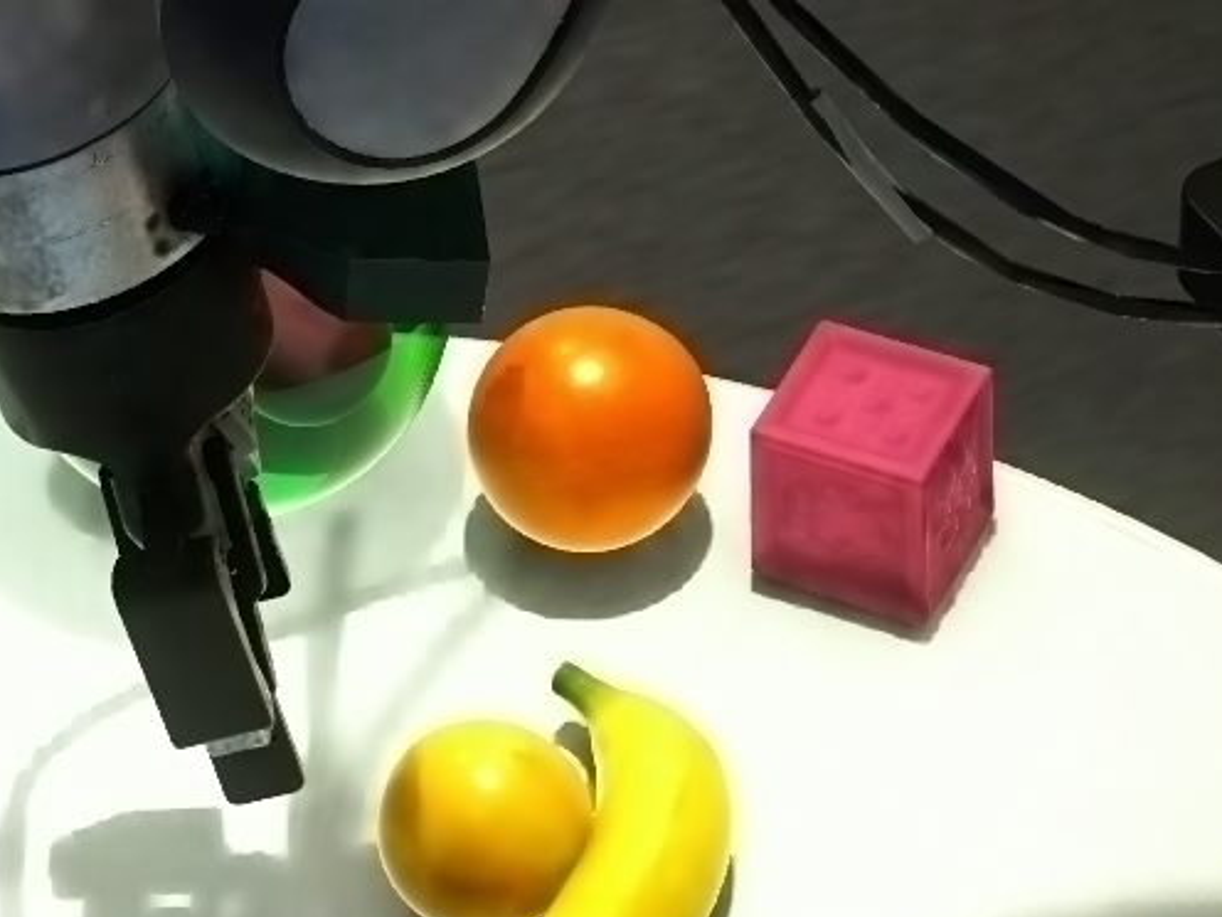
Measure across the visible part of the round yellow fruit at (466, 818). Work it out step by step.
Real span ~ 5.7 cm
Edges: (387, 779), (571, 871)
Apparent span = sqrt((571 - 387)**2 + (871 - 779)**2) = 206 px
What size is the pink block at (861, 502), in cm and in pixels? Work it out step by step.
Real span ~ 7.7 cm
Edges: (832, 598), (910, 345)
Apparent span = sqrt((910 - 832)**2 + (598 - 345)**2) = 265 px
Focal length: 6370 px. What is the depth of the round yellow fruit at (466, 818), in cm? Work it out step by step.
Distance = focal length * real span / apparent span = 6370 * 5.7 / 206 = 176.3 cm
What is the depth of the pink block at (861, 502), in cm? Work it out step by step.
Distance = focal length * real span / apparent span = 6370 * 7.7 / 265 = 185.1 cm
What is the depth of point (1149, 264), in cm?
359.4
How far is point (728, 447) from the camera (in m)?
1.916
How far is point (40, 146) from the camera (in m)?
1.547
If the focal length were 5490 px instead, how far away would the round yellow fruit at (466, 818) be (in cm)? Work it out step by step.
Distance = focal length * real span / apparent span = 5490 * 5.7 / 206 = 151.9 cm
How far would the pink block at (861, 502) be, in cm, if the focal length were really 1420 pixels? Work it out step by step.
Distance = focal length * real span / apparent span = 1420 * 7.7 / 265 = 41.3 cm
